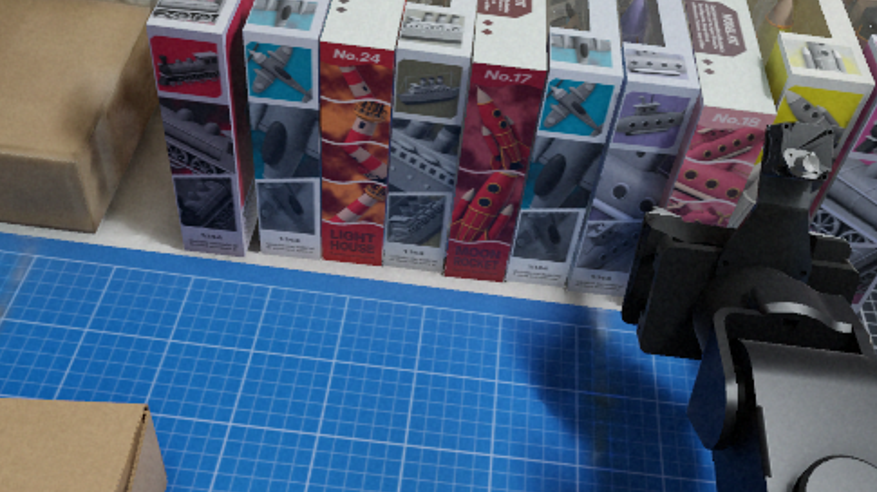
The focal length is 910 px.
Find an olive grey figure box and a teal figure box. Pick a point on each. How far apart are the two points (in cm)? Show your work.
Olive grey figure box: at (431, 104), depth ≈ 51.1 cm
Teal figure box: at (281, 76), depth ≈ 50.1 cm
Offset in the image plane ≈ 8.3 cm
Depth offset = 51.1 − 50.1 = 1.0 cm
Distance = √(offset in the image plane² + depth offset²) = √(8.3² + 1.0²) = 8.4 cm
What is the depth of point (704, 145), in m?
0.51
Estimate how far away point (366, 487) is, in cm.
49.8
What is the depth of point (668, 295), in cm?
46.7
